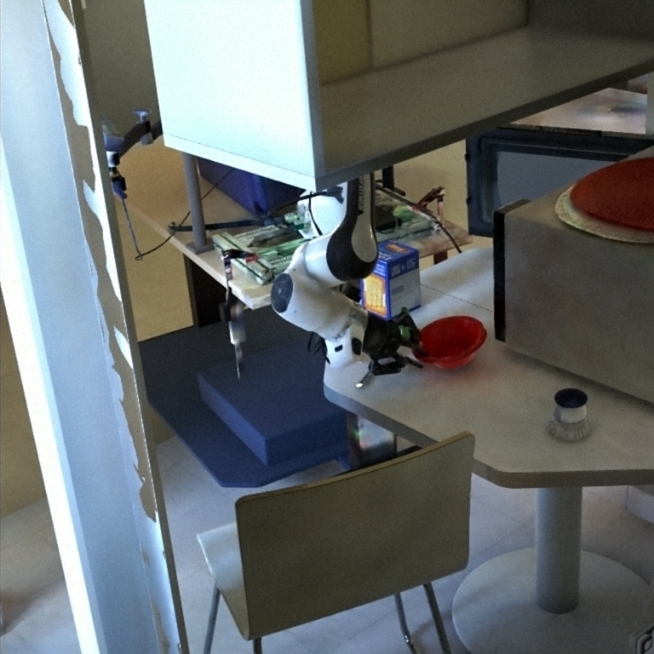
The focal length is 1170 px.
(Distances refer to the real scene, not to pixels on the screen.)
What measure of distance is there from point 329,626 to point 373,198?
1.102m

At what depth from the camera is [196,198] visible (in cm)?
285.6

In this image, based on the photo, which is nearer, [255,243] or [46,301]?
[46,301]

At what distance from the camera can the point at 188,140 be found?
140.8 centimetres

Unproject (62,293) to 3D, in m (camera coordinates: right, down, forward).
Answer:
(-0.389, -0.049, 1.728)

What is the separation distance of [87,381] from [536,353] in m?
0.895

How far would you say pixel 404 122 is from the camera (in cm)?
139.9

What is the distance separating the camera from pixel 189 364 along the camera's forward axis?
3.635m

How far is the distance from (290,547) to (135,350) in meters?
0.420

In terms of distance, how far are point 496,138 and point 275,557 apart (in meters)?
1.229

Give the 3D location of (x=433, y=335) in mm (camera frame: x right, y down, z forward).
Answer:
(214, 18, 2348)

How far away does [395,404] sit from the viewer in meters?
2.194

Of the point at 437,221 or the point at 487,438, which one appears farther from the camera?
the point at 437,221

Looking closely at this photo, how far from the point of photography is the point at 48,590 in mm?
2931

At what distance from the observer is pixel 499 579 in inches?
110.06

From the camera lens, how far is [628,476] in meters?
1.956

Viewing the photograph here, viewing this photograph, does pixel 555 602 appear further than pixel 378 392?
Yes
